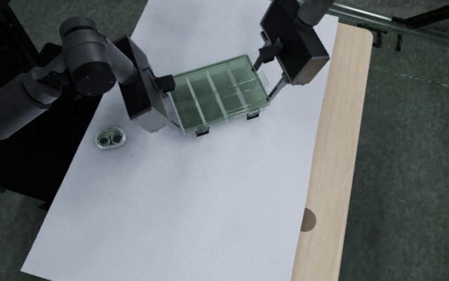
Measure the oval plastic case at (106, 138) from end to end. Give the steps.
Physical span ≈ 6.4 cm
Opposite edges: (94, 141), (125, 135)
Span in the image = √((125 − 94)² + (141 − 135)²) = 32 px
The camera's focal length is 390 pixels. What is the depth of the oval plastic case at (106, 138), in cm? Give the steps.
Distance from the camera = focal length × physical span ÷ span in the image = 390 × 6.4 ÷ 32 = 78.0 cm
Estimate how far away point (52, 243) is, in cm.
74.6
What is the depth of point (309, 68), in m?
0.706
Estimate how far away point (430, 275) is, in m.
1.365
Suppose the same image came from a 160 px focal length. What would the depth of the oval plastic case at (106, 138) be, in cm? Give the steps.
Distance from the camera = focal length × physical span ÷ span in the image = 160 × 6.4 ÷ 32 = 32.0 cm
